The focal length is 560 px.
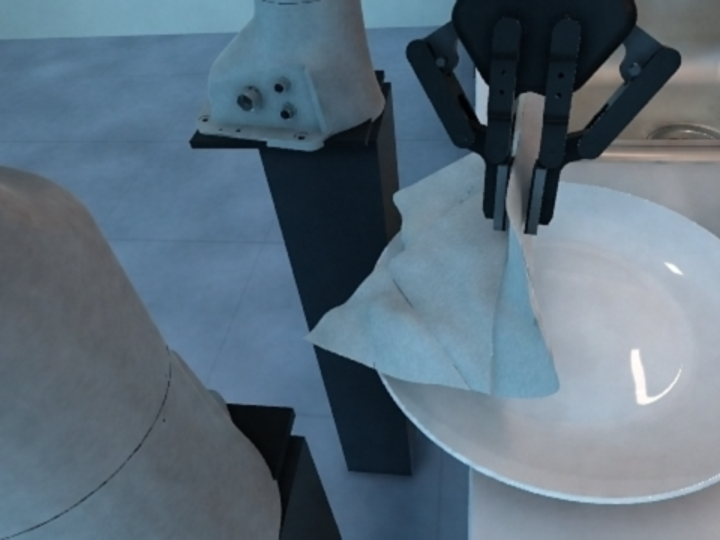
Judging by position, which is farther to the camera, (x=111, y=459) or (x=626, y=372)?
(x=626, y=372)

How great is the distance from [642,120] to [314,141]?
494 millimetres

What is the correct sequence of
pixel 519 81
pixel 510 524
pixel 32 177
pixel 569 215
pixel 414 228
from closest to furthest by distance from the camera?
pixel 32 177, pixel 519 81, pixel 510 524, pixel 414 228, pixel 569 215

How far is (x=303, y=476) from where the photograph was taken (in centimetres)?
37.2

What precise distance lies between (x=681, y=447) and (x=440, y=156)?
6.043 feet

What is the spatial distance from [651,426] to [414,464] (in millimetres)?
976

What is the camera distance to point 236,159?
2182mm

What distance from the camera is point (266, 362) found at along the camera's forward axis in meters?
1.465

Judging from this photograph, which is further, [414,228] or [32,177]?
[414,228]

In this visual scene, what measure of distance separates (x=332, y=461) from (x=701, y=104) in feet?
3.227

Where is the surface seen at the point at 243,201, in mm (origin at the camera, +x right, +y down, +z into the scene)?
(-405, -240, 1981)

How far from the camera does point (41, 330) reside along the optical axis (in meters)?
0.165

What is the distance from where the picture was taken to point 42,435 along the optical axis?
178 mm

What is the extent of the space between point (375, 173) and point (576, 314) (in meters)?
0.344

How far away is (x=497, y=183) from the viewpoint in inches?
11.45

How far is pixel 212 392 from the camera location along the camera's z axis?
0.389m

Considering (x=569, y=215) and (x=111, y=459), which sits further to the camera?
(x=569, y=215)

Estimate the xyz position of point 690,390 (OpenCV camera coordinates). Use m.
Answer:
(0.193, 0.070, 0.315)

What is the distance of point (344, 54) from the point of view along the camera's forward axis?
1.926 feet

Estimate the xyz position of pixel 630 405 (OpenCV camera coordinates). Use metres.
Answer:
(0.157, 0.078, 0.315)

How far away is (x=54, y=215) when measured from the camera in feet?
0.564

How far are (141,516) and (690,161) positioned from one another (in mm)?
498

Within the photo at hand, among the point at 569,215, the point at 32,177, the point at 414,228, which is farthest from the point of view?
the point at 569,215
